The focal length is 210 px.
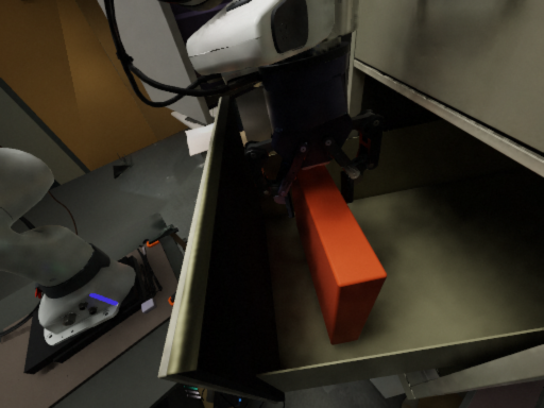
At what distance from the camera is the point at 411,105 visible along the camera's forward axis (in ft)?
1.252

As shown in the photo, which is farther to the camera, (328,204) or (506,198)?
(506,198)

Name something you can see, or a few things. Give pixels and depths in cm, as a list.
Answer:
- orange box [351, 288]: 17.9 cm

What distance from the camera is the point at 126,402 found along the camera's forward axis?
1.465 feet

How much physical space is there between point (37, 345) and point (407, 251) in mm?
867

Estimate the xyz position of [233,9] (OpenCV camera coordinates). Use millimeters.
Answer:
(-23, -113, 122)

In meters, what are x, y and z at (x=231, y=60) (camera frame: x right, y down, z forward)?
(-0.022, -0.079, 0.115)

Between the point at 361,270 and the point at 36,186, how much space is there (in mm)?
578

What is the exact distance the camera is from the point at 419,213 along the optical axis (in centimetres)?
46.1

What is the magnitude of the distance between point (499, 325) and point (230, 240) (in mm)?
411

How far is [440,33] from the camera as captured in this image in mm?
167

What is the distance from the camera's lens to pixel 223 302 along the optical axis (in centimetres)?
13.4

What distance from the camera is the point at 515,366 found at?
0.523 ft

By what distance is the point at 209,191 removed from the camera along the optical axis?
168 millimetres

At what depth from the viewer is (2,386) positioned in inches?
19.63

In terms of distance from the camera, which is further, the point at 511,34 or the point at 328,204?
the point at 328,204

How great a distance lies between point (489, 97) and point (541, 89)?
0.028m

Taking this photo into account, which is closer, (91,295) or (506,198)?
(506,198)
